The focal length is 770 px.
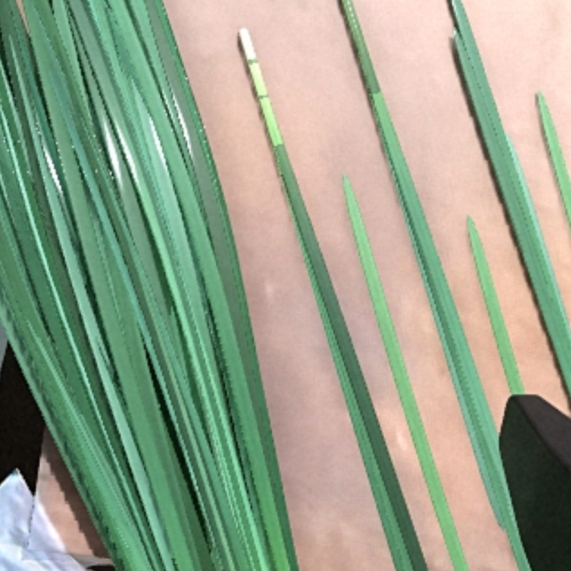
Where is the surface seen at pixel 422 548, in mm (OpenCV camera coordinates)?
(53, 103, 305)

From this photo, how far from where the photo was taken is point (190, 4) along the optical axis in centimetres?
29.7

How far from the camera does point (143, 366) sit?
25.9 cm

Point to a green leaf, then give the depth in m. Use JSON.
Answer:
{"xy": [375, 285], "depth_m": 0.305}

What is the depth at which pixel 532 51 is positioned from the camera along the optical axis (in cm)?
32.3

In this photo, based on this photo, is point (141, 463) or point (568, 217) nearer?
point (141, 463)

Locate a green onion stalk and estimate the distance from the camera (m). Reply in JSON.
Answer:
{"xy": [427, 254], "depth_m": 0.307}

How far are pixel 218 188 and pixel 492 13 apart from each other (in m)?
0.139

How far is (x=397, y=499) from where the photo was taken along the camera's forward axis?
11.87 inches

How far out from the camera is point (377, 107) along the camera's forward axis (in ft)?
1.005

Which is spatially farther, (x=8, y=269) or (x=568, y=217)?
(x=568, y=217)

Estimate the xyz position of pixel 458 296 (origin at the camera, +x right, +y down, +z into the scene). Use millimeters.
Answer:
(69, 4, 312)

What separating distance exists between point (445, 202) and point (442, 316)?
46 millimetres

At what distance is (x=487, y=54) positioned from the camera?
0.319m

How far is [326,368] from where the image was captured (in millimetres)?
301

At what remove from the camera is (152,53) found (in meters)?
0.271

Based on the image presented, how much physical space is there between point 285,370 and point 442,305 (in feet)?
0.220

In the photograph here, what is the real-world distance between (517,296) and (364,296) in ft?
0.209
